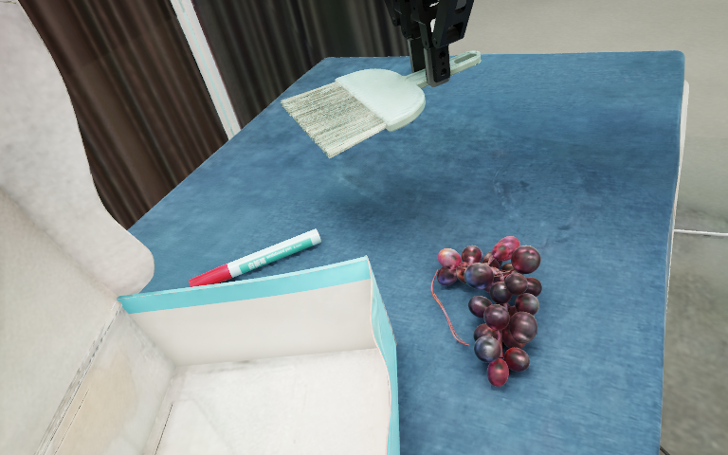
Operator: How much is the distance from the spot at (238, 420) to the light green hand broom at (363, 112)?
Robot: Around 10.8 inches, point to point.
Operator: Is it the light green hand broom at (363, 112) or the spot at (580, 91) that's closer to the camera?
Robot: The closer one is the light green hand broom at (363, 112).
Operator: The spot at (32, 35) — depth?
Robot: Roughly 10.9 inches from the viewpoint.
